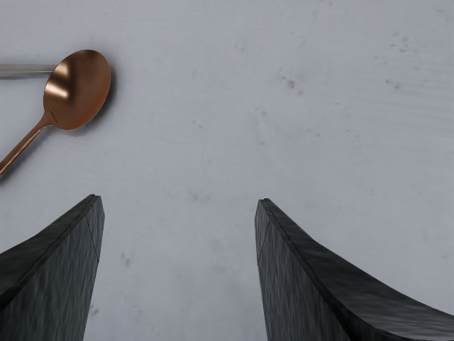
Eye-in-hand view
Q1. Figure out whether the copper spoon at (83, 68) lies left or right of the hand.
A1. left

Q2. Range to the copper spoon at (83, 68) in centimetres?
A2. 32 centimeters

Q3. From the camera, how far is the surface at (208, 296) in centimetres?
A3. 26 centimeters

